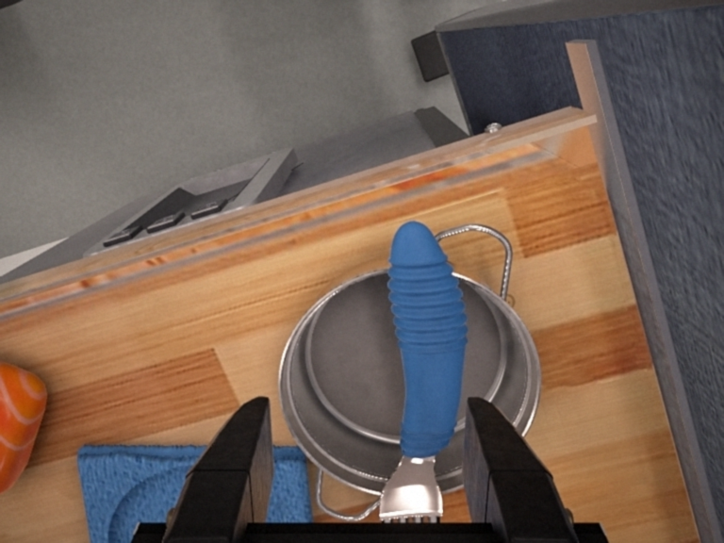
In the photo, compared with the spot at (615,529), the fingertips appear higher.
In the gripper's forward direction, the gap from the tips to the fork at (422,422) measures 0.055 m.
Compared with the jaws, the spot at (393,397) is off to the right.
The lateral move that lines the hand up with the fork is 0.021 m to the right.
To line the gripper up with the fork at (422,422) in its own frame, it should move 0.021 m to the right and 0.032 m down.
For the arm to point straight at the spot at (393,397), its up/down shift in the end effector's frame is 0.048 m down.
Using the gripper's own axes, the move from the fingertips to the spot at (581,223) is 0.085 m to the right, 0.030 m up and 0.100 m forward.
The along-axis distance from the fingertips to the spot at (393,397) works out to 0.097 m.
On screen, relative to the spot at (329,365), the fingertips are lower.
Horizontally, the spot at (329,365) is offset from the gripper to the left.
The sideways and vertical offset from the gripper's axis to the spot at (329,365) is 0.016 m to the left and 0.033 m down.
